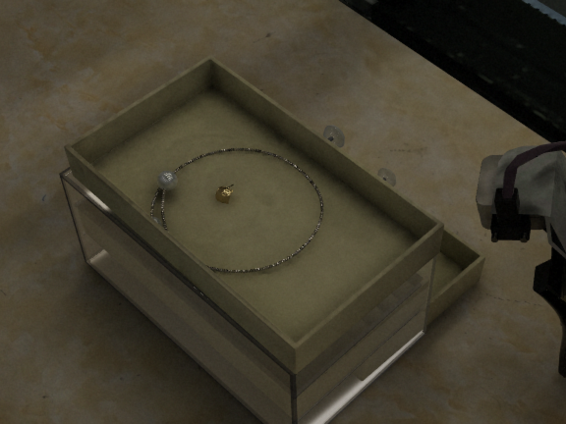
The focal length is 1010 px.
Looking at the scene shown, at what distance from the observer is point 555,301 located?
0.61 m

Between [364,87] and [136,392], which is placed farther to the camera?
[364,87]

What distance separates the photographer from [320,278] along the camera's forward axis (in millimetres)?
648

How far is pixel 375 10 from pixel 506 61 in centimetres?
14.2

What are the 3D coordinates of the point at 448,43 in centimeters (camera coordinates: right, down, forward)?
(15.6, -15.9, 95.4)

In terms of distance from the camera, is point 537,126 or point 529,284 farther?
point 537,126

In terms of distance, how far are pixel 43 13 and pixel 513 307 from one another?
54.1 cm

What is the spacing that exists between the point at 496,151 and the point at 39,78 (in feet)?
1.37

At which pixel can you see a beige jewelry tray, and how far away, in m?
(349,244), 0.665 m

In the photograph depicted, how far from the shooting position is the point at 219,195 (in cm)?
68.9

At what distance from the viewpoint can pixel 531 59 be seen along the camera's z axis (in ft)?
3.07

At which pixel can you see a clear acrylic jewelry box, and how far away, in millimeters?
(411, 304), 689 millimeters

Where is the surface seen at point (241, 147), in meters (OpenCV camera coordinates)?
(-0.030, -0.046, 0.724)

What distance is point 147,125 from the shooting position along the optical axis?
739 millimetres

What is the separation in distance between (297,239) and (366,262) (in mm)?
49

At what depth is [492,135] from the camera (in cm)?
87.4

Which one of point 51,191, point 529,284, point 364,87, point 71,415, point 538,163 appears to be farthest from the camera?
point 364,87

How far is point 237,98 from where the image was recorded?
74.9 centimetres

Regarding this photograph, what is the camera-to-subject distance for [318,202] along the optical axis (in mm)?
689
